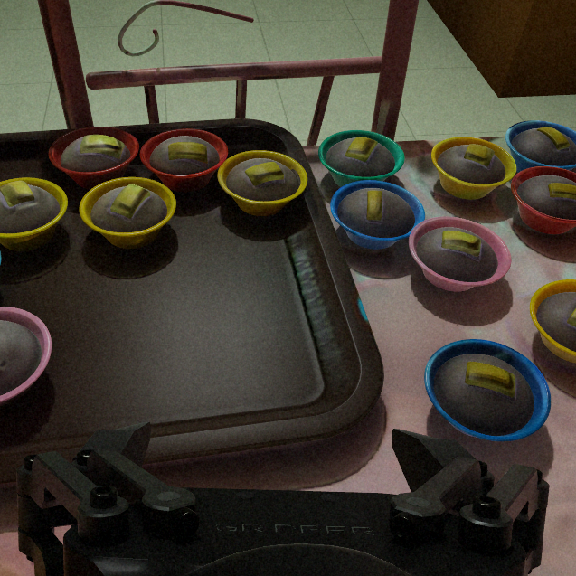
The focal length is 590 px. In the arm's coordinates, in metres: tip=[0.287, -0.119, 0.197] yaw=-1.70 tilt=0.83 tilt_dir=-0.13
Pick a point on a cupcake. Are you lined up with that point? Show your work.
Cupcake: at (474, 376)
Spot straight below the gripper: (259, 541)
Gap right in the picture ≈ 0.133 m
Gap up in the picture ≈ 0.095 m
Picture right, in the arm's axes = (cos(yaw), sin(yaw)) = (cos(-1.70), sin(-1.70)) = (-0.129, -0.992)
Picture up, in the arm's axes = (-sin(yaw), cos(yaw)) = (0.992, -0.129)
Move = gap right · picture right + gap up · picture up = 0.133 · (-0.129, -0.992) + 0.095 · (0.992, -0.129) = (0.077, -0.144) m
Goal = tip + move = (0.287, -0.119) + (0.077, -0.144) = (0.364, -0.263) m
Length of the move = √(0.077² + (-0.144)²) = 0.163 m
Lined up (within 0.02 m)? 0.163 ≥ 0.02, so no
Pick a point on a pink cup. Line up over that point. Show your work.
Pink cup: at (17, 355)
Spot straight below the gripper: (259, 541)
Gap right in the picture ≈ -0.153 m
Gap up in the picture ≈ 0.100 m
Picture right, in the arm's axes = (cos(yaw), sin(yaw)) = (cos(-1.70), sin(-1.70)) = (-0.129, -0.992)
Picture up, in the arm's axes = (-sin(yaw), cos(yaw)) = (0.992, -0.129)
Move = gap right · picture right + gap up · picture up = -0.153 · (-0.129, -0.992) + 0.100 · (0.992, -0.129) = (0.119, 0.139) m
Goal = tip + move = (0.287, -0.119) + (0.119, 0.139) = (0.406, 0.020) m
Length of the move = √(0.119² + 0.139²) = 0.183 m
Lined up already (within 0.02 m)? 0.183 ≥ 0.02, so no
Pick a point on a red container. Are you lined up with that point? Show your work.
Red container: at (562, 205)
Spot straight below the gripper: (259, 541)
Gap right in the picture ≈ 0.248 m
Gap up in the picture ≈ 0.274 m
Picture right, in the arm's axes = (cos(yaw), sin(yaw)) = (cos(-1.70), sin(-1.70)) = (-0.129, -0.992)
Picture up, in the arm's axes = (-sin(yaw), cos(yaw)) = (0.992, -0.129)
Move = gap right · picture right + gap up · picture up = 0.248 · (-0.129, -0.992) + 0.274 · (0.992, -0.129) = (0.240, -0.281) m
Goal = tip + move = (0.287, -0.119) + (0.240, -0.281) = (0.527, -0.400) m
Length of the move = √(0.240² + (-0.281)²) = 0.370 m
Lined up (within 0.02 m)? 0.370 ≥ 0.02, so no
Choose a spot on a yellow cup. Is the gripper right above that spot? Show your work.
Yellow cup: at (35, 220)
Spot straight below the gripper: (259, 541)
Gap right in the picture ≈ -0.176 m
Gap up in the picture ≈ 0.235 m
Picture right, in the arm's axes = (cos(yaw), sin(yaw)) = (cos(-1.70), sin(-1.70)) = (-0.129, -0.992)
Picture up, in the arm's axes = (-sin(yaw), cos(yaw)) = (0.992, -0.129)
Move = gap right · picture right + gap up · picture up = -0.176 · (-0.129, -0.992) + 0.235 · (0.992, -0.129) = (0.256, 0.144) m
Goal = tip + move = (0.287, -0.119) + (0.256, 0.144) = (0.543, 0.025) m
Length of the move = √(0.256² + 0.144²) = 0.294 m
Lined up (within 0.02 m)? 0.294 ≥ 0.02, so no
